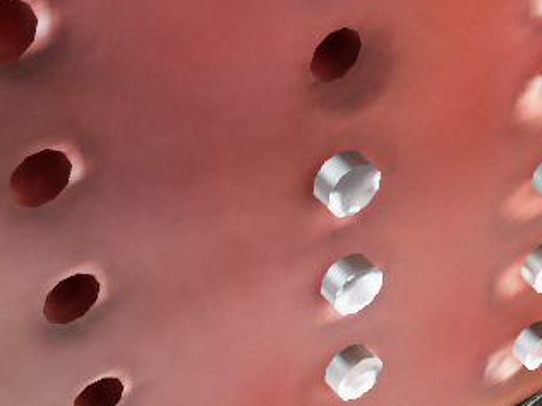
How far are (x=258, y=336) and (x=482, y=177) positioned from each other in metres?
0.031

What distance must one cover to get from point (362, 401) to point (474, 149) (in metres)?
0.036

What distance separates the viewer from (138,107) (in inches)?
4.42

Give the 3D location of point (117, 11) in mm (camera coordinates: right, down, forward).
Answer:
(-12, -15, 105)

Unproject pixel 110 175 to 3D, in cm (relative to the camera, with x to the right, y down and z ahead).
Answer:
(-1.4, -0.2, 11.5)

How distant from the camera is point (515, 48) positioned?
0.137 metres

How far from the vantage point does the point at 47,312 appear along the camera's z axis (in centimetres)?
12.3

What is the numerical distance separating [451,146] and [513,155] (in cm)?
1.1

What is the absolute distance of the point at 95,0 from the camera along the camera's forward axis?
0.340ft

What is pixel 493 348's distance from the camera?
6.73 inches

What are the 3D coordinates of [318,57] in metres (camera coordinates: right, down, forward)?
(0.004, -0.014, 0.127)

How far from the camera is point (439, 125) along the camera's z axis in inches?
5.40

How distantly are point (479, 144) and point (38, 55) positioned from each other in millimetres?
57

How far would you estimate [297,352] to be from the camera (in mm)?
146

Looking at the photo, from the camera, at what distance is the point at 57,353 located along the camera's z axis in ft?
0.409

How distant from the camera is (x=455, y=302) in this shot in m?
0.159
